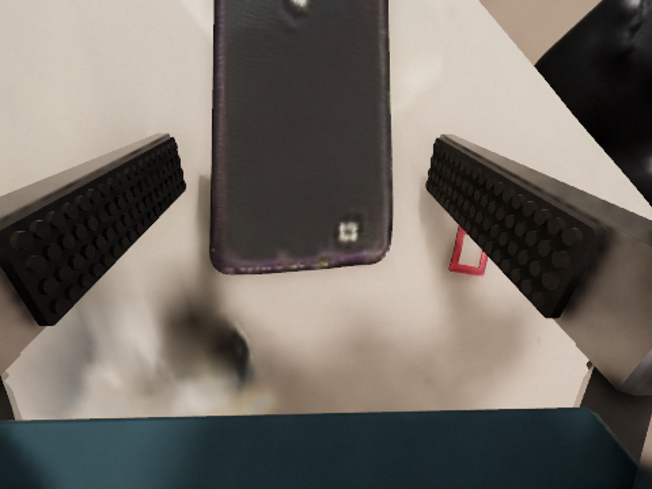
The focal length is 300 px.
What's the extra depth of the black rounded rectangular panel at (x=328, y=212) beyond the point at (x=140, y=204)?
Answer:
5.6 centimetres
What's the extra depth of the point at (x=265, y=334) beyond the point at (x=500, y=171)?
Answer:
6.1 centimetres
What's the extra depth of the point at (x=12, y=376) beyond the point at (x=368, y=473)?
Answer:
11.2 centimetres
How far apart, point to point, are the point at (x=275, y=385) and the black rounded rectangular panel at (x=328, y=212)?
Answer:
8.2 centimetres
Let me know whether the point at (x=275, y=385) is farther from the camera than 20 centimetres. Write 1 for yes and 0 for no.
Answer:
0
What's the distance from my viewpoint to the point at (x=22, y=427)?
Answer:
2.1 centimetres
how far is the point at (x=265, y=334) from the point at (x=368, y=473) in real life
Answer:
12.5 centimetres
